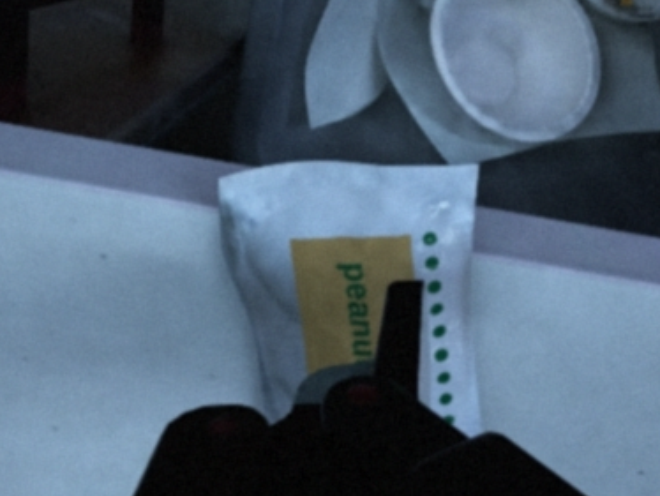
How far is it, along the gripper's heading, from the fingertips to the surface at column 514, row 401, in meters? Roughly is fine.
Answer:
0.05 meters along the approach axis.
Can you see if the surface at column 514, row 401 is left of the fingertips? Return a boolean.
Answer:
True
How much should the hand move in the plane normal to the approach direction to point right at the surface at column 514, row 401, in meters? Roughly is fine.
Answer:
The gripper should go 0.01 meters to the left and 0.06 meters down.
